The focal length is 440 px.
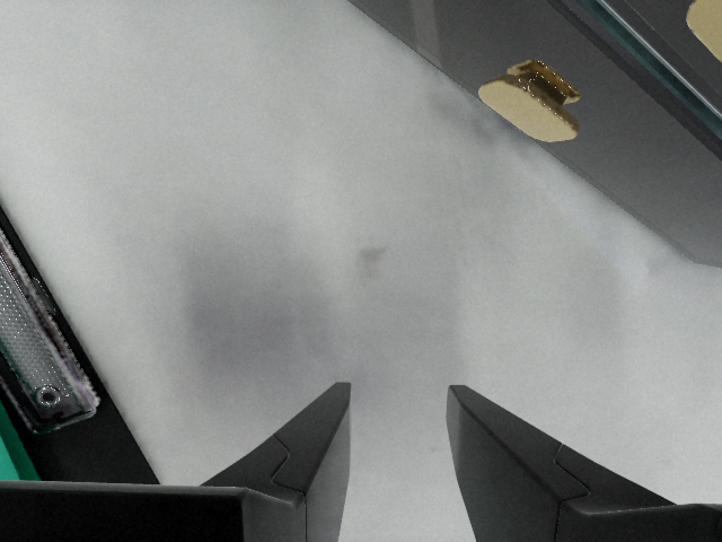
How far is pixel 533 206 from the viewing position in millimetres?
218

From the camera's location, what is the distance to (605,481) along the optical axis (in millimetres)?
63

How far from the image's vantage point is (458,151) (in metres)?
0.201

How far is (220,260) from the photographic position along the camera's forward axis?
0.181 metres

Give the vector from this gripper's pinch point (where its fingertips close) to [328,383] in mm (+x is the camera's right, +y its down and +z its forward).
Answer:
(-25, 19, 96)

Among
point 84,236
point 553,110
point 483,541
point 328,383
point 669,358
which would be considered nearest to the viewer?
point 483,541

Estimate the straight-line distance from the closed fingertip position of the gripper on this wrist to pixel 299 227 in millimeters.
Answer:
99

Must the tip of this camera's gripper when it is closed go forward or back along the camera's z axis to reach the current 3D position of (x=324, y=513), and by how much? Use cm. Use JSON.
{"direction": "back", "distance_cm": 3.9}

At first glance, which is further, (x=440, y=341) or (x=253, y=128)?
(x=440, y=341)

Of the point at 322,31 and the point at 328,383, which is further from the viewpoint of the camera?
the point at 328,383

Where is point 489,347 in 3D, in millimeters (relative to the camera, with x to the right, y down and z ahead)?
(65, 39, 228)

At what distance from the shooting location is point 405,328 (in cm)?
21.2

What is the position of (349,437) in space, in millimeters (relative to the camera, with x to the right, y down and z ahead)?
(-3, 36, 95)

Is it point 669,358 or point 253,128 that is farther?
point 669,358

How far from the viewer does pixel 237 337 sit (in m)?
0.189

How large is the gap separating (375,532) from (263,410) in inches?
3.78

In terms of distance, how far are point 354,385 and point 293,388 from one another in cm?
2.9

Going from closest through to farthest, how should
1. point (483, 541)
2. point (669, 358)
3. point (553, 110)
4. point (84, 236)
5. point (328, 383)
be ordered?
point (483, 541)
point (553, 110)
point (84, 236)
point (328, 383)
point (669, 358)

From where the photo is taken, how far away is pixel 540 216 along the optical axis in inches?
8.67

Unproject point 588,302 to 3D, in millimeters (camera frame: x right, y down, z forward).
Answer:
(121, 17, 240)

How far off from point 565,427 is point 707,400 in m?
0.105

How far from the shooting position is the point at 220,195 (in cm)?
17.5

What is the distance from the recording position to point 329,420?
3.27 inches

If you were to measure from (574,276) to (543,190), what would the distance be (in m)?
0.050

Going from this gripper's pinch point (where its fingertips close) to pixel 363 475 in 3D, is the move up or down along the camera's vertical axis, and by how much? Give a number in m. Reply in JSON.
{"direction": "down", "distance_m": 0.070}

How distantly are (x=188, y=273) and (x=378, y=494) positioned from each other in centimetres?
14.7

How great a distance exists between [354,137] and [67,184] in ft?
0.367
